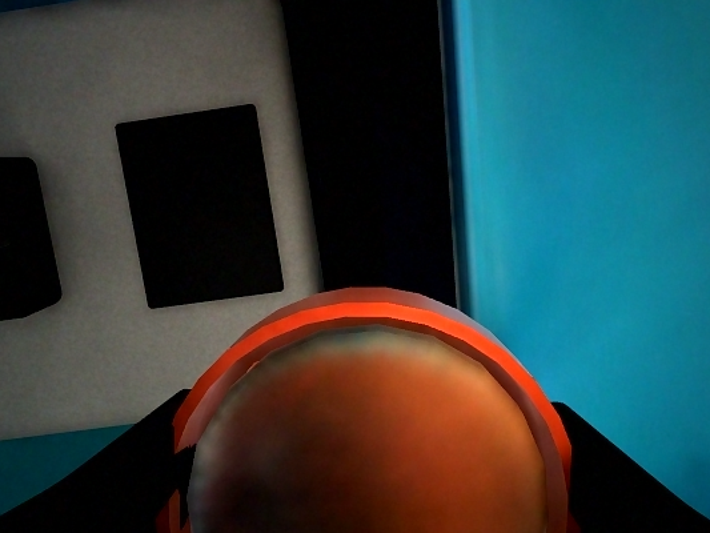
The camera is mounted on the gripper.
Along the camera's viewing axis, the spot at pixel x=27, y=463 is 103.5 cm out.
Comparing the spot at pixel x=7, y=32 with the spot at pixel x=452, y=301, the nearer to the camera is the spot at pixel x=7, y=32.
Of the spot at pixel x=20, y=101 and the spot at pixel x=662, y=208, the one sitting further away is the spot at pixel x=20, y=101.
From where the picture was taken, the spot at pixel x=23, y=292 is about 71.4 cm away.
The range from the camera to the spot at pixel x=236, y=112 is 75.3 cm.
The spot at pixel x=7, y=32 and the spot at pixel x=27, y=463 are 60.0 cm apart.
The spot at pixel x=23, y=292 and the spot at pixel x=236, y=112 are 27.7 cm apart.
